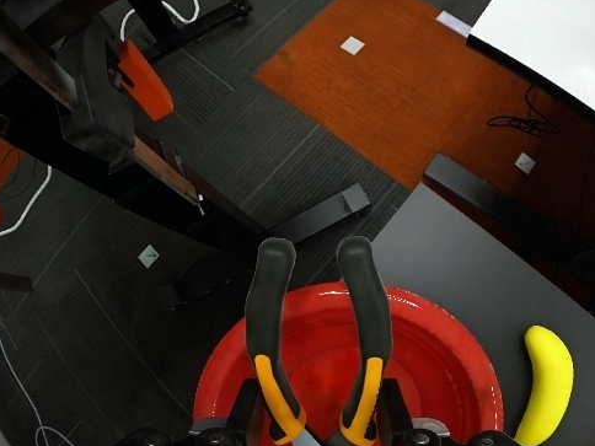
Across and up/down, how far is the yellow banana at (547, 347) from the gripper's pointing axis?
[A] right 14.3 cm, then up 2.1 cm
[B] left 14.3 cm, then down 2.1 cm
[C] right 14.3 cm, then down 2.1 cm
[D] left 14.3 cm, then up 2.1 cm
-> C
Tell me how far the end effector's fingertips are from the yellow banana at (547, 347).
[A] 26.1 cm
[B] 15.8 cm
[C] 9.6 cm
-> B
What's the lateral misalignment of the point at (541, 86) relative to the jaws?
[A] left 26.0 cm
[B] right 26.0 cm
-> B
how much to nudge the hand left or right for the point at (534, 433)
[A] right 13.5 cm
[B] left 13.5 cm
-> A
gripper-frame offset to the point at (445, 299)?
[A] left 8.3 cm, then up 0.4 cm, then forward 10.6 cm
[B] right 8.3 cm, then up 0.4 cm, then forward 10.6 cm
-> B
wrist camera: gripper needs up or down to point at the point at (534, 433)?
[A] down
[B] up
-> A
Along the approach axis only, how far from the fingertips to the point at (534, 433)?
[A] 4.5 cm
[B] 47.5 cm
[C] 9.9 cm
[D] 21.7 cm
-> A
